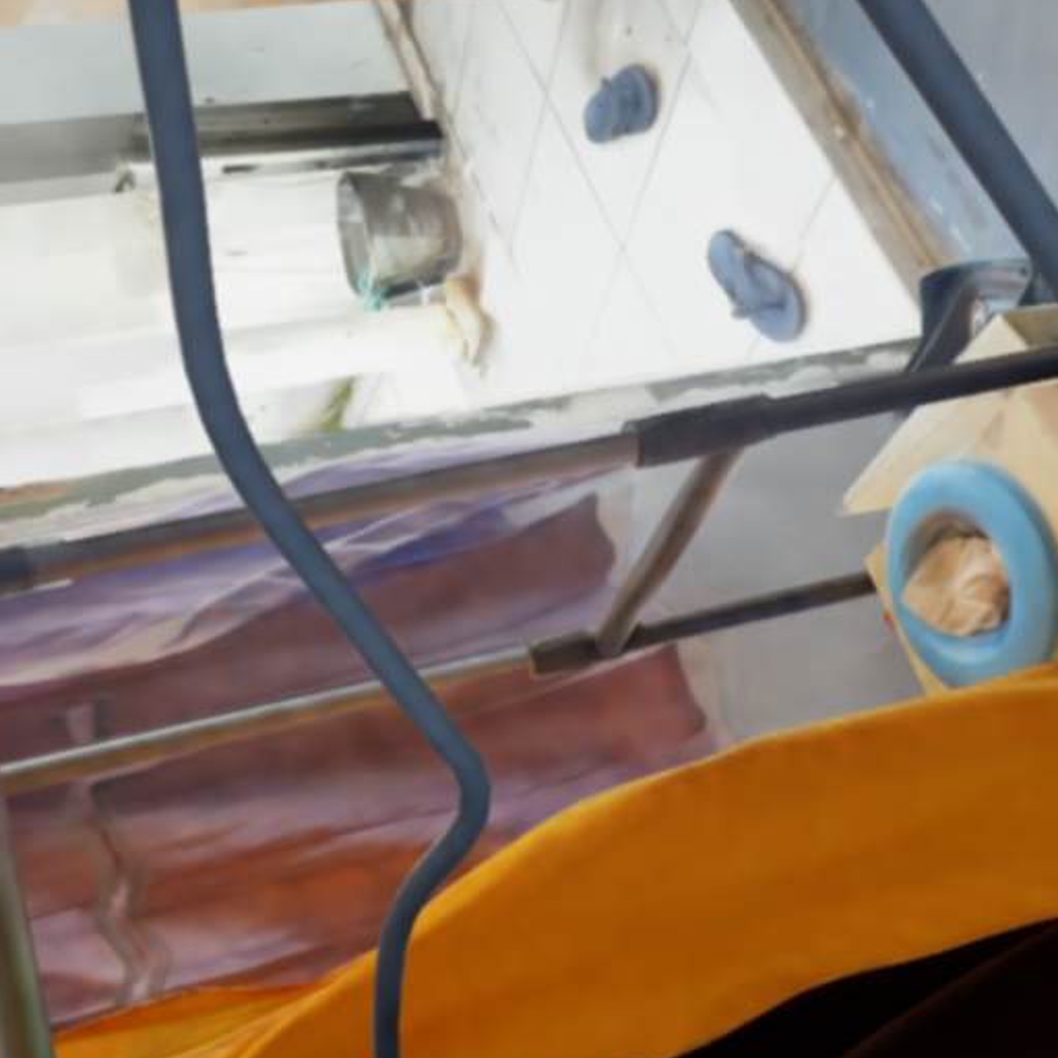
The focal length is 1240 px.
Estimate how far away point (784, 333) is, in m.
1.729
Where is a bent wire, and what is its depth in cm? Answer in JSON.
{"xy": [164, 91], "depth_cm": 6.2}
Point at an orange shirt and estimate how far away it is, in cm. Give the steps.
Location: (610, 920)
Edges: (783, 729), (865, 970)
Size in the image = sqrt((865 - 783)^2 + (970 - 729)^2) = 255 px
Real size ≈ 10.3 cm
Depth = focal length * real size / size in the image = 1240 * 10.3 / 255 = 50.1 cm
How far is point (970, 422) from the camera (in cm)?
91.3
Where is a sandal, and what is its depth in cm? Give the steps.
Location: (757, 300)
Edges: (735, 318), (774, 260)
Size in the image = sqrt((774 - 735)^2 + (318 - 260)^2) = 70 px
Real size ≈ 9.6 cm
Depth = focal length * real size / size in the image = 1240 * 9.6 / 70 = 170.1 cm
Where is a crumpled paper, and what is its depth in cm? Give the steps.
Location: (957, 585)
Edges: (924, 553), (995, 624)
Size in the image = sqrt((995 - 924)^2 + (624 - 553)^2) = 100 px
Real size ≈ 7.1 cm
Depth = focal length * real size / size in the image = 1240 * 7.1 / 100 = 88.0 cm
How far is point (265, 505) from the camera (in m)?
0.075
